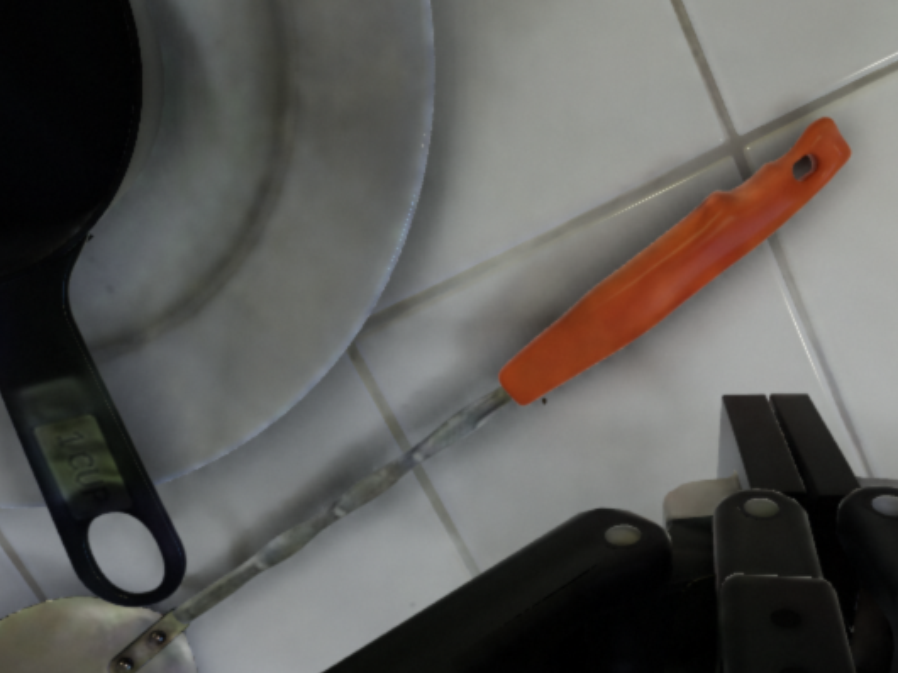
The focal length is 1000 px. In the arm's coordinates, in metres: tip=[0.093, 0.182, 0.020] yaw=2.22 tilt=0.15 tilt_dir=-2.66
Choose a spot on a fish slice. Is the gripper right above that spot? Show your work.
Fish slice: pixel (110, 651)
Where the gripper would land: (696, 337)
Gap right in the picture ≈ -0.160 m
Gap up in the picture ≈ -0.083 m
Picture right, in the arm's axes = (cos(yaw), sin(yaw)) = (cos(2.22), sin(2.22)) = (-0.605, 0.797)
Picture up, in the arm's axes = (-sin(yaw), cos(yaw)) = (-0.797, -0.605)
Move = gap right · picture right + gap up · picture up = -0.160 · (-0.605, 0.797) + (-0.083) · (-0.797, -0.605) = (0.163, -0.077) m
Goal = tip + move = (0.093, 0.182) + (0.163, -0.077) = (0.256, 0.105) m
Distance to move = √(0.163² + (-0.077)²) = 0.180 m
Lined up (within 0.02 m)? 0.180 ≥ 0.02, so no
